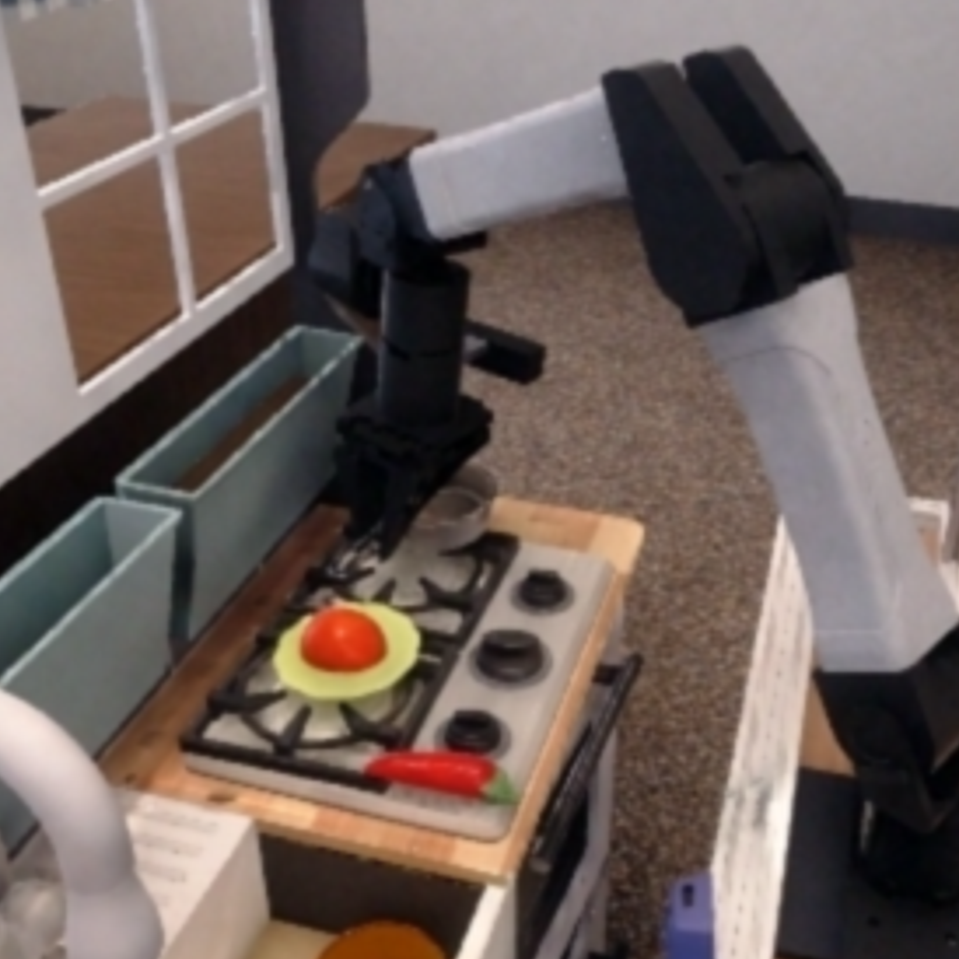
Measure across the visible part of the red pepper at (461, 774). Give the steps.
Real size ≈ 8.2 cm
Edge pixels: (378, 756), (510, 785)
Apparent size = √((510 - 378)² + (785 - 756)²) = 135 px
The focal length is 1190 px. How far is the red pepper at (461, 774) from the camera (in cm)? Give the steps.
Distance from the camera = focal length · real size / apparent size = 1190 · 8.2 / 135 = 72.3 cm
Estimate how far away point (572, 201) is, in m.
0.642
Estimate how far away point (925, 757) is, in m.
0.597
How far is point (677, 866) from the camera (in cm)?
135.6
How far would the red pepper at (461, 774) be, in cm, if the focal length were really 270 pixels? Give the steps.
Distance from the camera = focal length · real size / apparent size = 270 · 8.2 / 135 = 16.4 cm
